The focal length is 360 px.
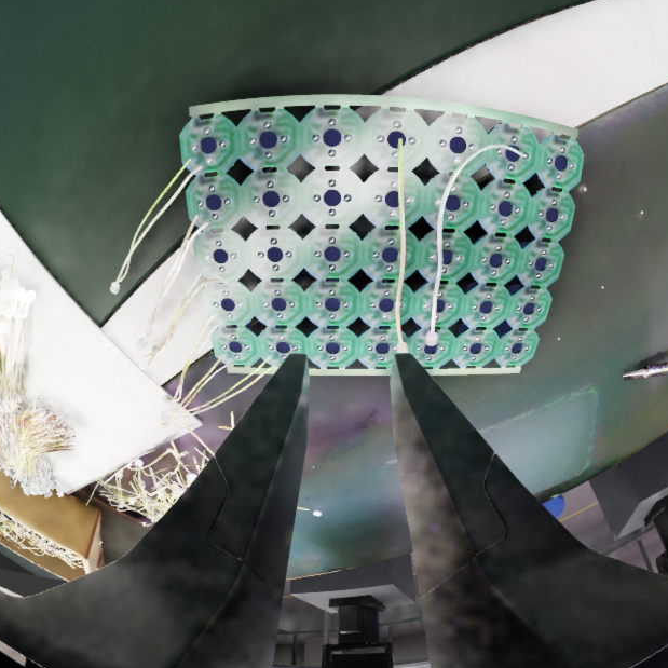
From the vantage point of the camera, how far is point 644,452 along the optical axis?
323mm

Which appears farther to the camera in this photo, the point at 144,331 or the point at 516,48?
the point at 144,331

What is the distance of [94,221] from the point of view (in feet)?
0.399

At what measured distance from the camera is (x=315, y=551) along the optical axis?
285 millimetres

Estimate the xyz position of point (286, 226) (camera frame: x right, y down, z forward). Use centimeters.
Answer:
(-1.5, -3.3, 10.7)

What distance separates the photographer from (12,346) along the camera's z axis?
14.1cm

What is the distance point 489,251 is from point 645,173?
0.094 metres

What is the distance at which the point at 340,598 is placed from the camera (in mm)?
391

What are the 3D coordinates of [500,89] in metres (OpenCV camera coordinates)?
(0.057, -0.084, 0.093)

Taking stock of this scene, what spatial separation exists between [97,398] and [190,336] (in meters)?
0.086

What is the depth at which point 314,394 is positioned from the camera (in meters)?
0.171

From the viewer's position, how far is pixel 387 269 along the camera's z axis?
114mm

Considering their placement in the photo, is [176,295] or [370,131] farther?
[176,295]

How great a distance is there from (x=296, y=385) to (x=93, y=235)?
12.2 centimetres

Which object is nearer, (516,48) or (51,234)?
(516,48)

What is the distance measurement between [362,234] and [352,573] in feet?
1.402

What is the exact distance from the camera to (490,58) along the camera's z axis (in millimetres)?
87
